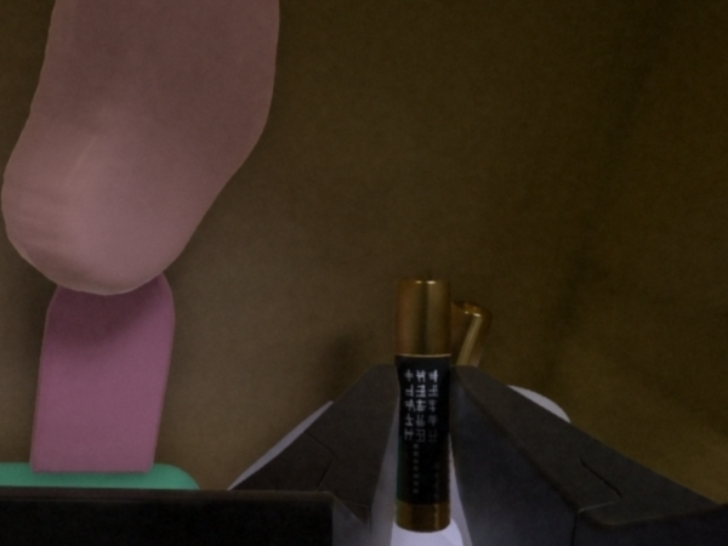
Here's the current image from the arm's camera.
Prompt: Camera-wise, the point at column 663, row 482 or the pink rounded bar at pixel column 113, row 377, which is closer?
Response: The point at column 663, row 482

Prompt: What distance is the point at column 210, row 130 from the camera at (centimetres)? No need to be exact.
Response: 9 centimetres

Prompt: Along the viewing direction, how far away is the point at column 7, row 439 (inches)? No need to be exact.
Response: 5 inches

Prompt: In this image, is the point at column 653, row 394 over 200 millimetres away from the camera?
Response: No

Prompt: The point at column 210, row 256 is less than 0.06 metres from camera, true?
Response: No

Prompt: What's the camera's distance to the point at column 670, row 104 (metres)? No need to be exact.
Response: 0.13 metres

